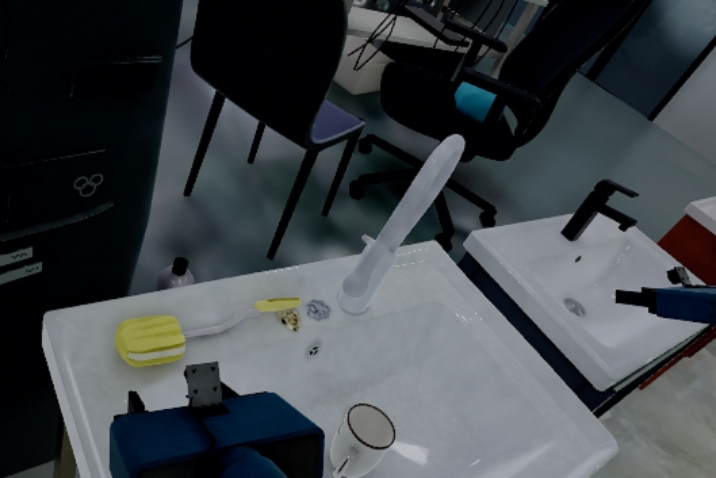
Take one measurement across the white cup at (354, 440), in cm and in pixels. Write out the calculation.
Physical size: about 7.4 cm
Endpoints: (337, 429), (380, 458)
Apparent size = sqrt((380 - 337)^2 + (458 - 429)^2) = 52 px
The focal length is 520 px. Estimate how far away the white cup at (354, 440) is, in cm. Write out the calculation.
Depth = focal length * physical size / apparent size = 520 * 7.4 / 52 = 74.0 cm
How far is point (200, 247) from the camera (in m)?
1.514
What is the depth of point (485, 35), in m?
2.035
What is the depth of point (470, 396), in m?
0.929
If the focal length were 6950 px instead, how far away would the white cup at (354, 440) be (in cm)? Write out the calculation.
Depth = focal length * physical size / apparent size = 6950 * 7.4 / 52 = 989.0 cm
